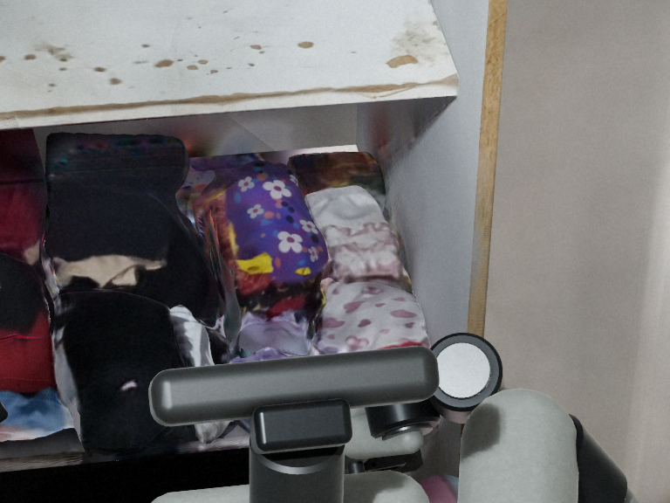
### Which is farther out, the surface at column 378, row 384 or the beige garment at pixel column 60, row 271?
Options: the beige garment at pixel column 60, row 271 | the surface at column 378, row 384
the beige garment at pixel column 60, row 271

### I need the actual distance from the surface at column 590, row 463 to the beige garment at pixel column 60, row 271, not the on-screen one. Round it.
3 ft.

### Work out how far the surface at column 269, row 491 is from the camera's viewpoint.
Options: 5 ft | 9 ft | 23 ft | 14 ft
5 ft

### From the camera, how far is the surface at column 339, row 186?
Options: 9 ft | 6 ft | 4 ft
9 ft

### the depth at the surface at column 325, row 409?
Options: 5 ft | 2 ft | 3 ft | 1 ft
5 ft

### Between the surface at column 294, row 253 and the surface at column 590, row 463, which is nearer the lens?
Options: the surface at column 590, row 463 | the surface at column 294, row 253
the surface at column 590, row 463

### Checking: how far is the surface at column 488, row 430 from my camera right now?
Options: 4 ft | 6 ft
6 ft

